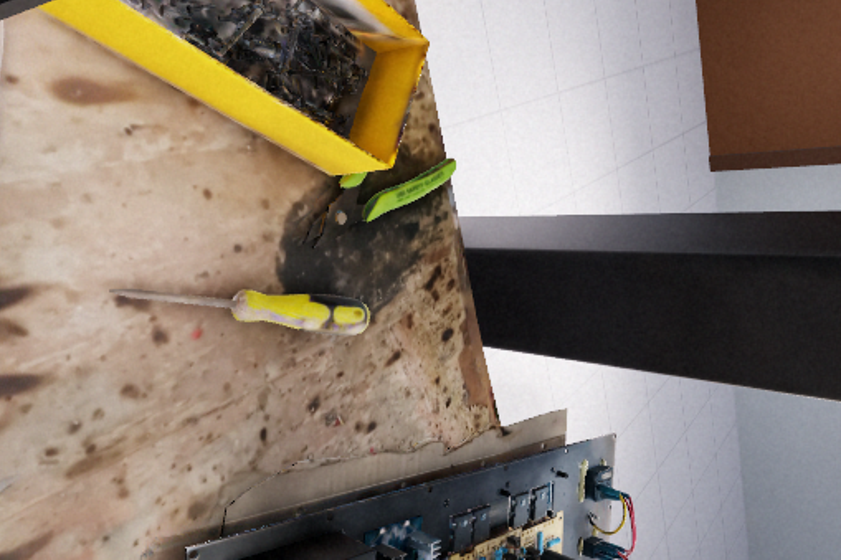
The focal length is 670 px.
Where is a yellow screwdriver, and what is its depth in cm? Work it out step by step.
Pixel: (324, 319)
Endpoints: (122, 289), (368, 319)
Apparent size = √((368 - 122)² + (319 - 289)²) = 248 px
Real size ≈ 13.8 cm
Depth = focal length × real size / apparent size = 670 × 13.8 / 248 = 37.3 cm
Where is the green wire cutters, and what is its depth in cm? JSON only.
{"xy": [408, 192], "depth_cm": 45.3}
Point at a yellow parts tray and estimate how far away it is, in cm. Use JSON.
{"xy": [392, 28], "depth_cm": 40.1}
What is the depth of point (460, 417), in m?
0.53
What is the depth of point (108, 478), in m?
0.33
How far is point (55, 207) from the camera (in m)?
0.30
